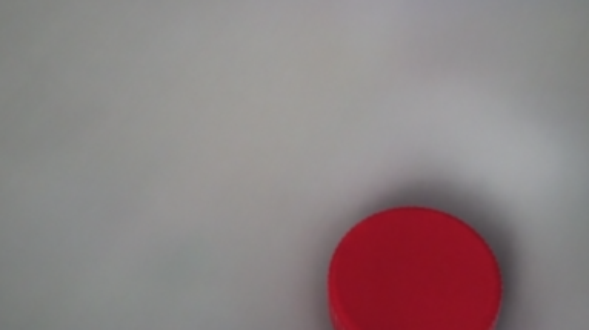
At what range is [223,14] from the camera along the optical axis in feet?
0.867

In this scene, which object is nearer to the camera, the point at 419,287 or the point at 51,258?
the point at 419,287

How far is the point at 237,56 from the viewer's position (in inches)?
10.01

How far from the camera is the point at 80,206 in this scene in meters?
0.228

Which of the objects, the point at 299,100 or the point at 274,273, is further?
the point at 299,100

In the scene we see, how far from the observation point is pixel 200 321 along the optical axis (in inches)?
8.14

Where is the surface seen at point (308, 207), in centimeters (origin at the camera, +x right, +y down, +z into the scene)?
(0.3, 1.1, 22.3)

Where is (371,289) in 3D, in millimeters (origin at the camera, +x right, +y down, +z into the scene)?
(17, 27, 195)

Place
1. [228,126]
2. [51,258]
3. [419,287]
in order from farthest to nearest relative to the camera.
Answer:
[228,126] → [51,258] → [419,287]

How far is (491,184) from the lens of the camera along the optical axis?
22.4cm

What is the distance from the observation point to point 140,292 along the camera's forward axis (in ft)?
0.696

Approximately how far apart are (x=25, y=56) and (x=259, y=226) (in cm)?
9.3

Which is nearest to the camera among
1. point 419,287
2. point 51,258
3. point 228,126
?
point 419,287

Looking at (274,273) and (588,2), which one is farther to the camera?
(588,2)

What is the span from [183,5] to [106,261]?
0.089 m

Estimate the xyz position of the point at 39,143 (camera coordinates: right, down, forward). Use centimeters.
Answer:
(-6.9, -0.6, 24.0)

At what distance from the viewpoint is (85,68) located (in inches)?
10.05

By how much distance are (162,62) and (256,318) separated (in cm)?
8.6

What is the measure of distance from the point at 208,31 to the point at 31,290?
9.2 cm

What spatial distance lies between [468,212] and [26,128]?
0.121 metres

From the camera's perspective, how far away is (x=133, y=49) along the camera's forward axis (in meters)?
0.258

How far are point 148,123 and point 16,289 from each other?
57 millimetres

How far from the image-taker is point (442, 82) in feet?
0.801
